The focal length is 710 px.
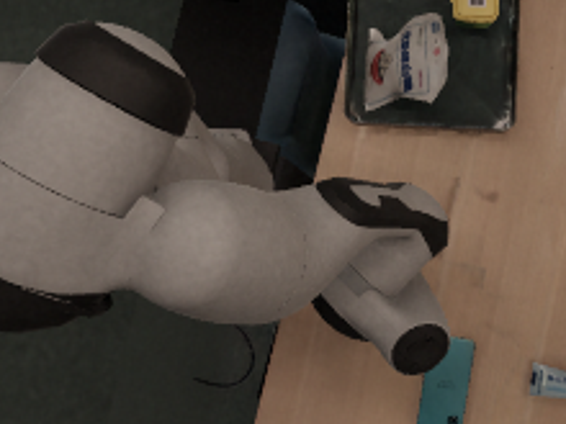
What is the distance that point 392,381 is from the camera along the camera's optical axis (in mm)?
1135

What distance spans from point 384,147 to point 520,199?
240 millimetres

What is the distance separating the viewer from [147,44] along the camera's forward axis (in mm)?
497

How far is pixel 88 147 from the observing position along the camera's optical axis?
0.47 m

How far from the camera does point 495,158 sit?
1.13 meters

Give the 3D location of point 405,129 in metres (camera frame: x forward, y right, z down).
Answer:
(1.156, 0.202, -0.136)

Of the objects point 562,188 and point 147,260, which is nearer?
point 147,260

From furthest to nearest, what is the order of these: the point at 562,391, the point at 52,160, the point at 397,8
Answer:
the point at 397,8, the point at 562,391, the point at 52,160

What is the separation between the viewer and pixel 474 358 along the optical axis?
1.11 meters

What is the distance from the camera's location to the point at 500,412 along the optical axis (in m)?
1.10

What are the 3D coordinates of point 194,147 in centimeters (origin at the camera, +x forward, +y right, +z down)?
(82.1, -9.2, -7.1)

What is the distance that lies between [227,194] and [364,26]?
736 mm

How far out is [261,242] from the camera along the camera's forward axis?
1.712ft

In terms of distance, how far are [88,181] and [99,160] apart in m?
0.01

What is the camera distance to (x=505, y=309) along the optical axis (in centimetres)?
111.0

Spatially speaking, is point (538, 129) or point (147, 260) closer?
point (147, 260)

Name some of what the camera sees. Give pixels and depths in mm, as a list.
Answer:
- white sugar bag [418, 39]: 1073 mm

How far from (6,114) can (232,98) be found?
1.43 metres
